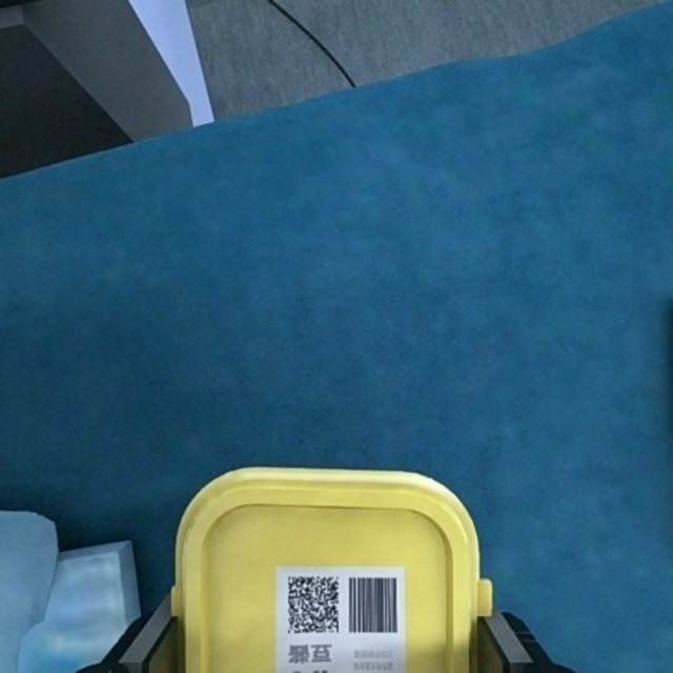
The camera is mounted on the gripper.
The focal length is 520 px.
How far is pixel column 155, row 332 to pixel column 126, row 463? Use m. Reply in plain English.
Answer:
Pixel column 126, row 463 lies at a distance from pixel column 155, row 332 of about 0.059 m.
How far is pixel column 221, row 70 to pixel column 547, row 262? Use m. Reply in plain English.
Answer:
Pixel column 547, row 262 lies at a distance from pixel column 221, row 70 of about 0.993 m.
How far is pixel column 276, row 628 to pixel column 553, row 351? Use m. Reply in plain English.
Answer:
Pixel column 553, row 351 lies at a distance from pixel column 276, row 628 of about 0.163 m.
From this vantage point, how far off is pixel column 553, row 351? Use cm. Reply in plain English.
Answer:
The range from the camera to pixel column 553, row 351 is 22.8 cm.
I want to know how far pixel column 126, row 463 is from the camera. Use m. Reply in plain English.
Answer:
The range from the camera to pixel column 126, row 463 is 0.228 m.
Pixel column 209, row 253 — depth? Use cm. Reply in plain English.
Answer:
The distance between the lens and pixel column 209, row 253 is 23.4 cm.
